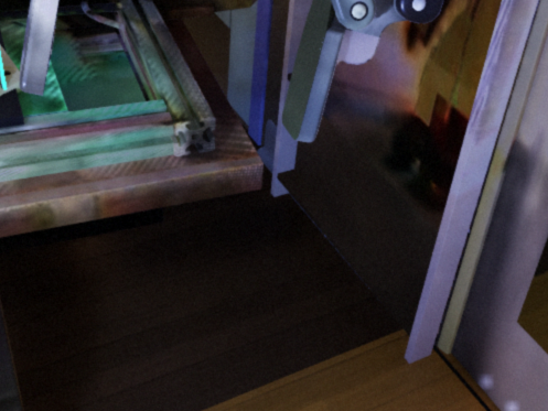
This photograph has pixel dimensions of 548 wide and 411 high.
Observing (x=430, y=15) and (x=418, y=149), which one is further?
(x=418, y=149)

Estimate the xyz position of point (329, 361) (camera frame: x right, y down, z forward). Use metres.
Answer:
(0.104, 0.294, 1.526)

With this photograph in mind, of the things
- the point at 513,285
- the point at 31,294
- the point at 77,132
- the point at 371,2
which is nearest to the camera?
the point at 371,2

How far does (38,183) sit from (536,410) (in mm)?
977

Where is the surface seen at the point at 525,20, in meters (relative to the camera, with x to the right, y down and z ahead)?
(0.346, -0.255, 1.089)

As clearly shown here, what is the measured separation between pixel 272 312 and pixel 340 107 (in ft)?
1.400

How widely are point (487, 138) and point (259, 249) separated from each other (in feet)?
2.203

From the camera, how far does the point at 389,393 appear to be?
1479 millimetres

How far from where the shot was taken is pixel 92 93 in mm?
860

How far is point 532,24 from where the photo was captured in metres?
1.124

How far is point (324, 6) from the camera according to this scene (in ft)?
0.809

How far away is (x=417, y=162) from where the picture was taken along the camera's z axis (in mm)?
1419

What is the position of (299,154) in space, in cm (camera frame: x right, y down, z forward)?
(5.7, -11.4, 181.7)

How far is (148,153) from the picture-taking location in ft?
2.511

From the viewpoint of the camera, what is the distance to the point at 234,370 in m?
1.496

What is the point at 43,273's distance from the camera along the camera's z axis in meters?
1.648

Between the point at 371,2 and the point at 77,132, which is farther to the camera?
the point at 77,132

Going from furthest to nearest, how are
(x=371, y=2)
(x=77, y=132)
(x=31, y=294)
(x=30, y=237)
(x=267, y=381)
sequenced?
(x=31, y=294)
(x=267, y=381)
(x=30, y=237)
(x=77, y=132)
(x=371, y=2)

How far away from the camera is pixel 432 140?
136.2cm

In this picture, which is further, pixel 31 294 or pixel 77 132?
pixel 31 294

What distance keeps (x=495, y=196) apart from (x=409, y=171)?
18.8 centimetres

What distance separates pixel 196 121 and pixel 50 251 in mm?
1017

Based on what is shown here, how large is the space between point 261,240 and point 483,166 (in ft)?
2.103
